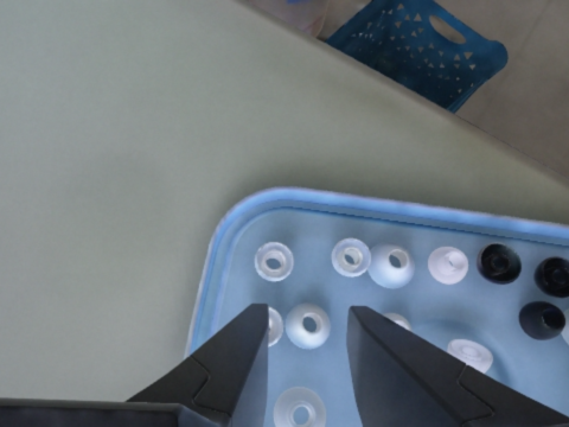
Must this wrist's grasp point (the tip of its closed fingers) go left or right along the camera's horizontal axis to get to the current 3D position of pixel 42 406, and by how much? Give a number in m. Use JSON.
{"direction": "left", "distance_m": 0.024}

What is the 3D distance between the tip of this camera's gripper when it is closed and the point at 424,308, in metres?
0.06

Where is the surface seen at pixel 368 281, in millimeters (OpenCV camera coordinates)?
(28, 23, 159)

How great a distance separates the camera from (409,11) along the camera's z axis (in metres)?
0.97

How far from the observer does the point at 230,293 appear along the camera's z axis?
0.15 meters

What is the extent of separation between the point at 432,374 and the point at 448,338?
91mm

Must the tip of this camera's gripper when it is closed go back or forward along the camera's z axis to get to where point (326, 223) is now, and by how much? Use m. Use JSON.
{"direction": "forward", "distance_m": 0.054}

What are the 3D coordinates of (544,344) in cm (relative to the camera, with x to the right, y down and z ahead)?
(8.4, 4.3, 15.8)

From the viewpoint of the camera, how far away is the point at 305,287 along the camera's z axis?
0.513 feet

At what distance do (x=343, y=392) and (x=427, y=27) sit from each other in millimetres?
957

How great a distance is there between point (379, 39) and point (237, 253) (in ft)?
3.23

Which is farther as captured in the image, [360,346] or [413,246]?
[413,246]

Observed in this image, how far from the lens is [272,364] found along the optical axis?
147 mm

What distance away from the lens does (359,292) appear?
15.8 cm

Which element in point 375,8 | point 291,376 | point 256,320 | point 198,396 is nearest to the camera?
point 198,396

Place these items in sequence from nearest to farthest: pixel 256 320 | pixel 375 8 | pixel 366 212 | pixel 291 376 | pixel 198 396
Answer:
pixel 198 396 < pixel 256 320 < pixel 291 376 < pixel 366 212 < pixel 375 8

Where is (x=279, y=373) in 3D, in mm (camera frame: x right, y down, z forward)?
(-2, 50, 146)

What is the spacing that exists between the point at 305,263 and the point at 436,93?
38.97 inches

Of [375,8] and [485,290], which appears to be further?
[375,8]

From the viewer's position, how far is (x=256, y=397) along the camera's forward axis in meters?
0.08

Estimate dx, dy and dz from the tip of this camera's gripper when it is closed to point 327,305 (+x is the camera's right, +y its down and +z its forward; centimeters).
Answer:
(0.9, 0.4, 4.5)

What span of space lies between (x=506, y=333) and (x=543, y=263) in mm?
26

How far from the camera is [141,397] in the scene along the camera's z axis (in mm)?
60

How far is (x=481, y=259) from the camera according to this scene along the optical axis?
0.16 meters

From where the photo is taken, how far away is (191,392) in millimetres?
62

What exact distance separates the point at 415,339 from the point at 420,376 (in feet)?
0.05
